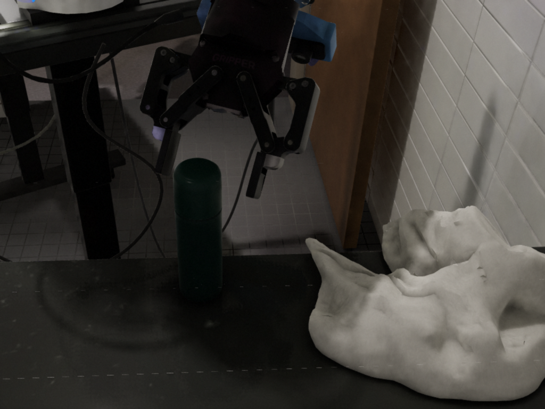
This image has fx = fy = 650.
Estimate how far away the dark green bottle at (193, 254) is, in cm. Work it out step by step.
Real size ~ 3.8 cm
Opposite edges: (177, 255), (221, 254)
Size in pixels = sqrt((221 - 177)**2 + (255 - 254)**2) = 44 px
Distance = focal length * real size / size in pixels = 650 * 3.8 / 44 = 56.1 cm
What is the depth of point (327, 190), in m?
2.14
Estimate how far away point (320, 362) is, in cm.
53.3
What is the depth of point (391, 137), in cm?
184.7
